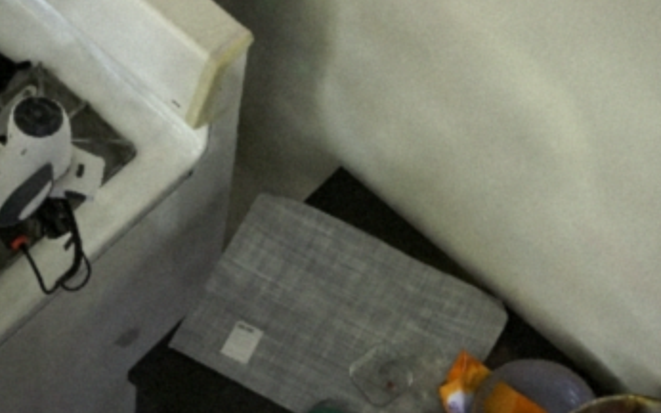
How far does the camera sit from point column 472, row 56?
I'd estimate 14.2 feet.
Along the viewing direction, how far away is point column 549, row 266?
It's roughly 15.1 feet from the lens.
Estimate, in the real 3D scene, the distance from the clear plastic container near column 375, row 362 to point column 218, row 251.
approx 1.6 feet
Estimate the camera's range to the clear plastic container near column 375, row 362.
I'd say 15.4 feet.
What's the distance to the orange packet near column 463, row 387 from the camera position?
About 15.2 feet.
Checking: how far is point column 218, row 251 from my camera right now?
Maybe 16.6 feet.
